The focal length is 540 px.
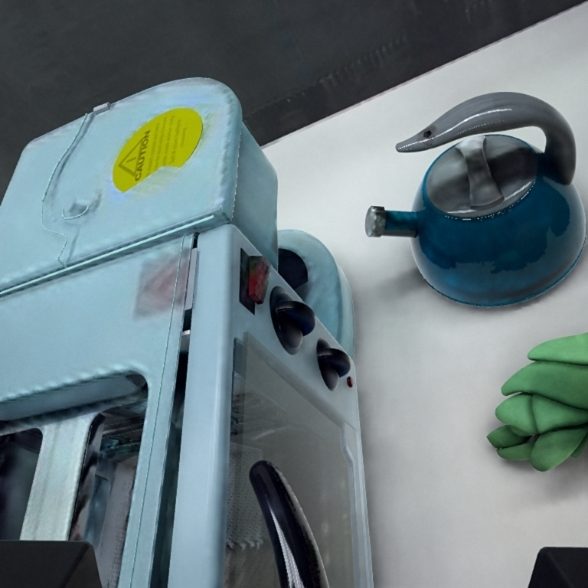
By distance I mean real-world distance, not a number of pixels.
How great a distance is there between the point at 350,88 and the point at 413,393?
79.2 centimetres

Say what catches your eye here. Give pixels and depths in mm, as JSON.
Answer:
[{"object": "kitchenware", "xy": [507, 174], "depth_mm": 354}, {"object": "kettle", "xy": [553, 222], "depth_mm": 353}]

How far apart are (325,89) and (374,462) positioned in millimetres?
822

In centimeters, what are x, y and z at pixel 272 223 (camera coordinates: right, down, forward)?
(-1.3, -4.2, 32.0)

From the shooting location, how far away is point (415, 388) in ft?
1.28

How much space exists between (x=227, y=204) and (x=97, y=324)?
83mm

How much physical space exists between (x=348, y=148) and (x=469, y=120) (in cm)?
23.6

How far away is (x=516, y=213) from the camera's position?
346 mm

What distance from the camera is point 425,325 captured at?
0.41 meters

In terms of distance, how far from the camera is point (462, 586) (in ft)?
1.04

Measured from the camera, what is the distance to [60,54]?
2.986ft

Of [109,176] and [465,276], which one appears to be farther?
[465,276]

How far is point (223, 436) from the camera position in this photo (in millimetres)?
202

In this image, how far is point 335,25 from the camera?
93.9 centimetres

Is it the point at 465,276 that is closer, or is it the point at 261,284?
the point at 261,284

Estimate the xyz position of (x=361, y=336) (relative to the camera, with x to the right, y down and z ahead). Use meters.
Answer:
(0.054, 0.034, 0.432)

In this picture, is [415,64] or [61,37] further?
[415,64]

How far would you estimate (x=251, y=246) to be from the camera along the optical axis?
272 mm
